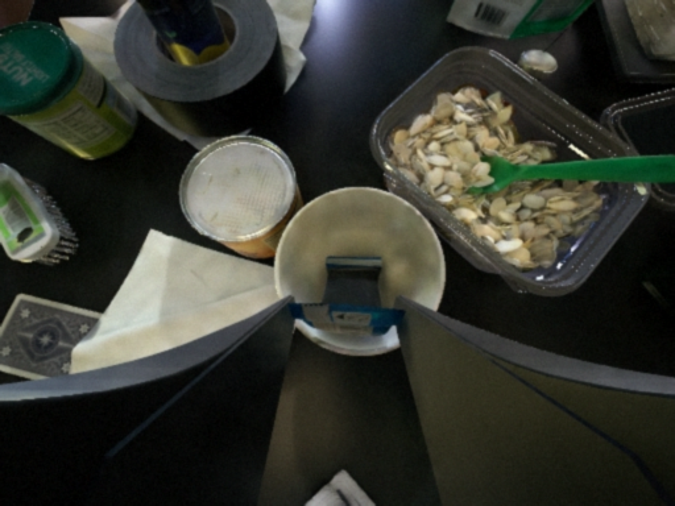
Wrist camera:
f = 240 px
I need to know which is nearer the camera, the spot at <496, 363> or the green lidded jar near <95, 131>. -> the spot at <496, 363>
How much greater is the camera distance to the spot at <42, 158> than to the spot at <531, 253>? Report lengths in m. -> approximately 0.061 m
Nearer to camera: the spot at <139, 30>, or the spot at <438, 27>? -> the spot at <139, 30>
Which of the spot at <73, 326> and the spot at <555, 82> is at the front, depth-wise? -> the spot at <73, 326>
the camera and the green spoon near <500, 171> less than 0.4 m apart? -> yep
